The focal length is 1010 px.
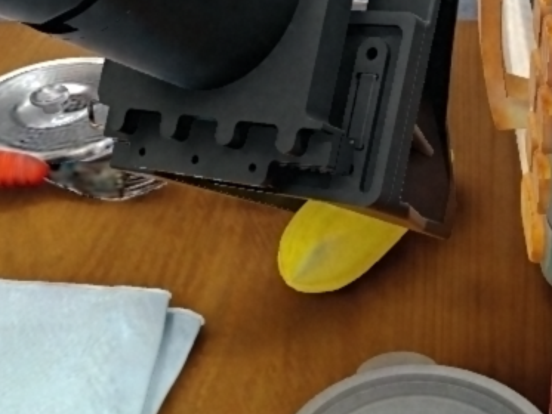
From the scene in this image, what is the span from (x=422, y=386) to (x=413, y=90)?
7.5 centimetres

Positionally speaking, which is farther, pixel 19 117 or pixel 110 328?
pixel 19 117

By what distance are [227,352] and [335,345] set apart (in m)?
0.035

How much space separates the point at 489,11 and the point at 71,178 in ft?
0.574

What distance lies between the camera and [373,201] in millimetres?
251

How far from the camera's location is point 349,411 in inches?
9.09

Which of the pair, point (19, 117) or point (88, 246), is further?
point (19, 117)

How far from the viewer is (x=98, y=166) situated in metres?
0.411

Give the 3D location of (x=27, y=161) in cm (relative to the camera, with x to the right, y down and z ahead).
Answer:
(-9.7, -1.8, 40.0)

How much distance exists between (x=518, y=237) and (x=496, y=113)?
44mm

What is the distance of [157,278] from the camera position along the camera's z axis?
14.03 inches

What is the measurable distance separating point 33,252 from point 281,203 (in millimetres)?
97

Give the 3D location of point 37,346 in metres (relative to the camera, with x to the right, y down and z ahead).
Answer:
(-0.074, 0.044, 0.316)

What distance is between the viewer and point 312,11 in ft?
0.821

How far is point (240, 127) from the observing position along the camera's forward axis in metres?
0.261

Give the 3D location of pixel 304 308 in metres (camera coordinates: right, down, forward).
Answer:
(0.009, 0.034, 0.336)

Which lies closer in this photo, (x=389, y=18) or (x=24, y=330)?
(x=389, y=18)

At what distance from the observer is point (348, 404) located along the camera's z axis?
0.233 m

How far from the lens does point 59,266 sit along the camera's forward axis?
368 millimetres

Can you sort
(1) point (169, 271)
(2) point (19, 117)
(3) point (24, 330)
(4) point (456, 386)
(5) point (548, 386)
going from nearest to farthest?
(4) point (456, 386) → (5) point (548, 386) → (3) point (24, 330) → (1) point (169, 271) → (2) point (19, 117)

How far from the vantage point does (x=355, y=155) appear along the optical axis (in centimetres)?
25.6

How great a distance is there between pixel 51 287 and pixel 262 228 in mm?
80

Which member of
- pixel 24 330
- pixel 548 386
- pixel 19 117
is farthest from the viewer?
pixel 19 117
